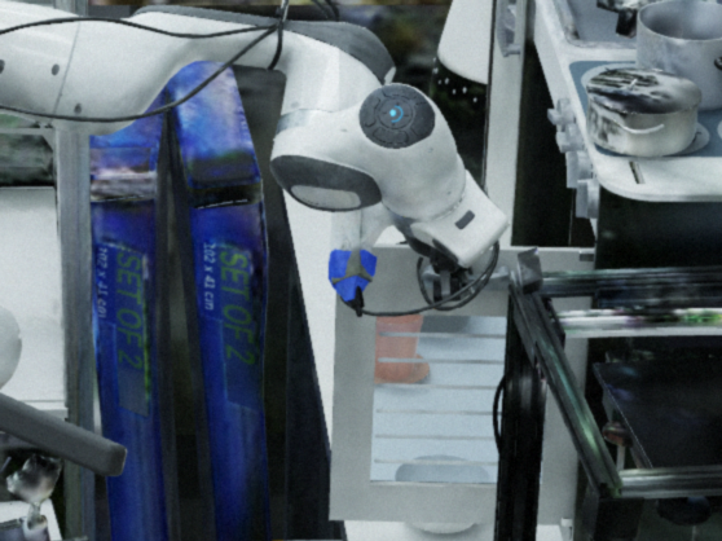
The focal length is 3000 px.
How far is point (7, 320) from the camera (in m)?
3.07
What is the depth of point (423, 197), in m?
2.88
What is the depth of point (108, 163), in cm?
392.4
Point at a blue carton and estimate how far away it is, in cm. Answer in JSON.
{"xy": [211, 264], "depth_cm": 397.3}
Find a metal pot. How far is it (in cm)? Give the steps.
Location: (664, 100)
Endpoints: (587, 91), (700, 91)
Apparent size = 700 − 587 = 113 px
Real size ≈ 12.0 cm
Distance from the camera = focal length × real size / apparent size = 3000 × 12.0 / 113 = 318.6 cm
